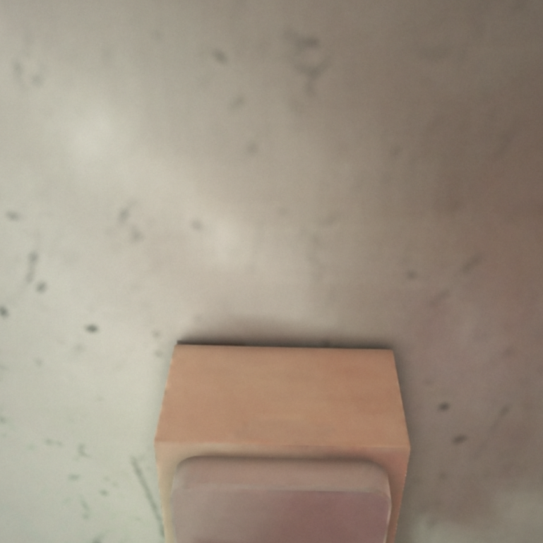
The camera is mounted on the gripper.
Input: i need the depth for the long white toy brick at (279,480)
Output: The depth at the long white toy brick at (279,480) is 3.3 inches.
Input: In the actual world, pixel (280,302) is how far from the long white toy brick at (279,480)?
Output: Taking depth into account, pixel (280,302) and the long white toy brick at (279,480) are 1.0 inches apart.
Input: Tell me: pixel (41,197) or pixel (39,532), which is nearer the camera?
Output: Of pixel (41,197) and pixel (39,532), the one in front from the camera's view is pixel (41,197).
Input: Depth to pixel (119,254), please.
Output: Judging by eye, pixel (119,254) is 3.8 inches from the camera.
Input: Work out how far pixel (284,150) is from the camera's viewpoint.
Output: Along the camera's viewing axis, pixel (284,150) is 3.4 inches out.
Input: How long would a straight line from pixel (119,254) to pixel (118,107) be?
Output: The actual distance between pixel (119,254) and pixel (118,107) is close to 0.8 inches.
